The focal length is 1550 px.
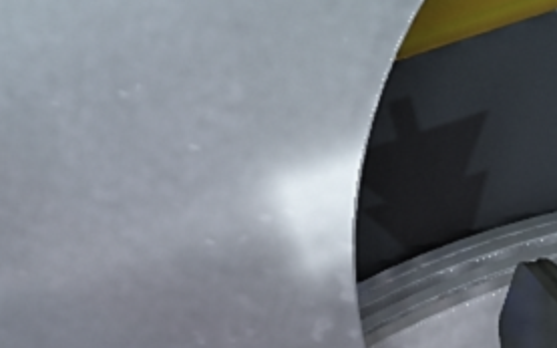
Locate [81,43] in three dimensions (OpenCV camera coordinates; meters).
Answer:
(-0.021, -0.014, 0.161)

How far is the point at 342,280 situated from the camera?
0.548ft

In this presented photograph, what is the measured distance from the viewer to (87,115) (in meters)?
0.162

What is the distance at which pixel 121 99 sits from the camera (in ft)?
0.532

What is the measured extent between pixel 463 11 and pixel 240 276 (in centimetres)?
4.1

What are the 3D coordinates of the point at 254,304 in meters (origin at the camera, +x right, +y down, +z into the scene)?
(-0.003, 0.014, 0.166)

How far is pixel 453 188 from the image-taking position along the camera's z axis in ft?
0.610

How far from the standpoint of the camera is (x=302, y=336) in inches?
6.59

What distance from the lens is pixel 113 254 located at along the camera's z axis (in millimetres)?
164

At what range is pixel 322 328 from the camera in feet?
0.550

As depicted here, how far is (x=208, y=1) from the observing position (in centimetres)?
16.2

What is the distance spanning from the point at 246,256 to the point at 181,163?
0.012 meters

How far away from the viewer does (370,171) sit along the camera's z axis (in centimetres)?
18.4

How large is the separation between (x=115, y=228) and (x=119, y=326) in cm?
1.1

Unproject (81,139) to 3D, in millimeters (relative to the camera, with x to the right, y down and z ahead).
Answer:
(-21, -4, 162)
